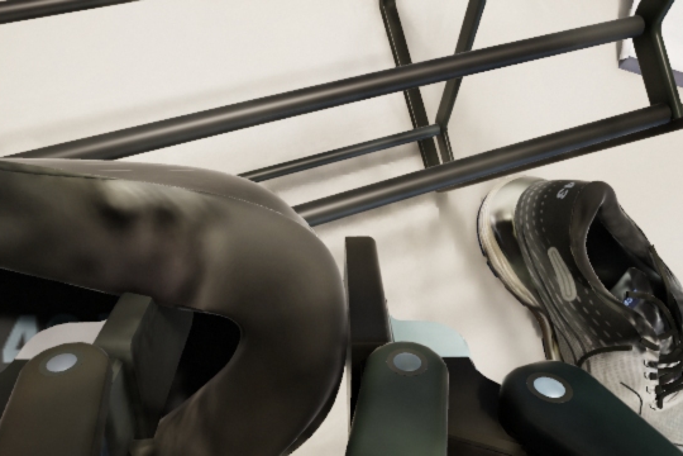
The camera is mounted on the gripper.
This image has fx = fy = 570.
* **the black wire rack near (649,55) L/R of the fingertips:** right
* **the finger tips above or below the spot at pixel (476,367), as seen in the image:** above
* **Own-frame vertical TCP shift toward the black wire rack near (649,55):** up
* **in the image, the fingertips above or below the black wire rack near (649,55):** below
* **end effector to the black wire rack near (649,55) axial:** 15.2 cm
